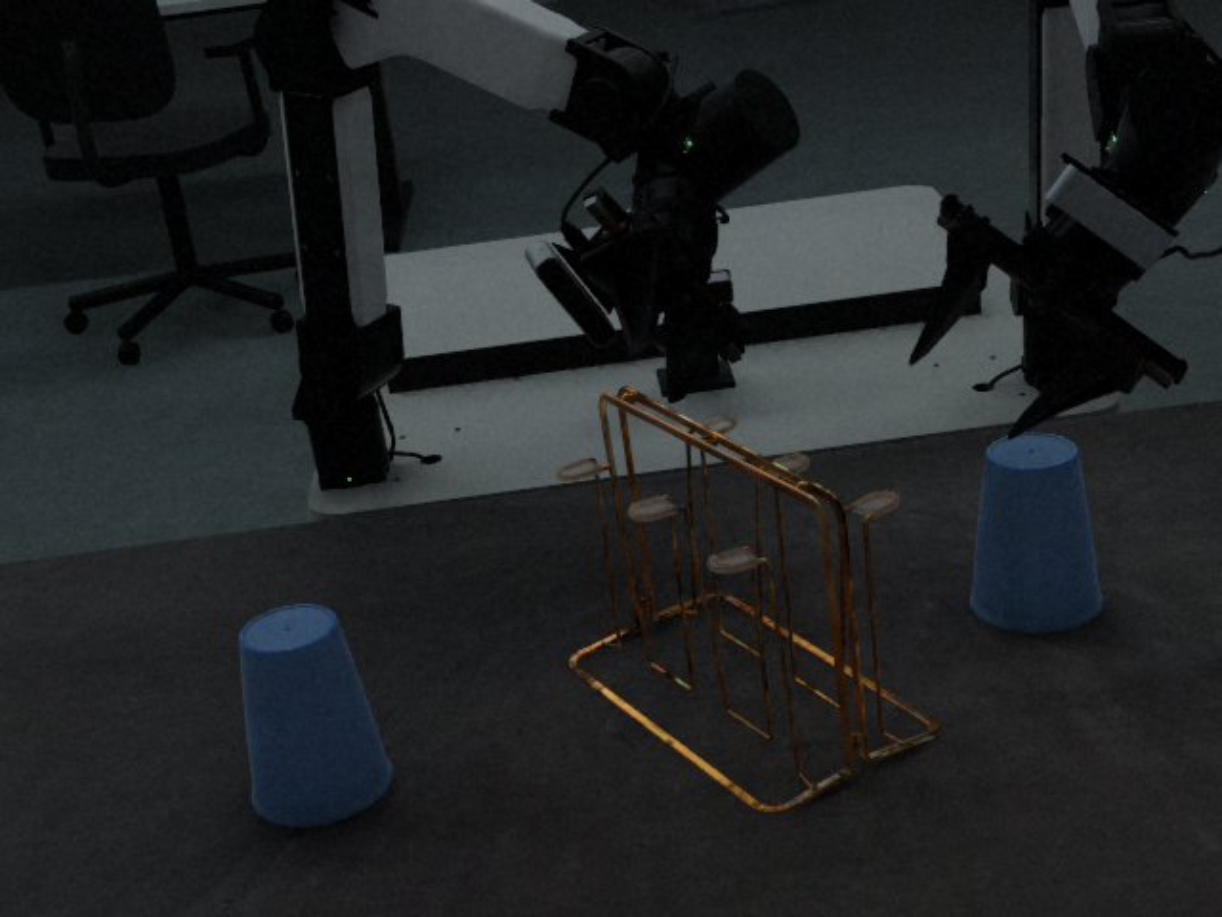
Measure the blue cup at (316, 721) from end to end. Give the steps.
Actual size ≈ 12.5 cm
Endpoints: (306, 603), (325, 823)
Apparent size = √((325 - 306)² + (823 - 603)²) = 221 px
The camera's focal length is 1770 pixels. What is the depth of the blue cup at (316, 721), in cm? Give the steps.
Depth = focal length × actual size / apparent size = 1770 × 12.5 / 221 = 100.1 cm
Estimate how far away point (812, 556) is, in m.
1.238
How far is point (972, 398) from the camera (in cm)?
146.5
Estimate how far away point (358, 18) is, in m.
1.253
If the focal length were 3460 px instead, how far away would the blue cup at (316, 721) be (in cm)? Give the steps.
Depth = focal length × actual size / apparent size = 3460 × 12.5 / 221 = 195.7 cm
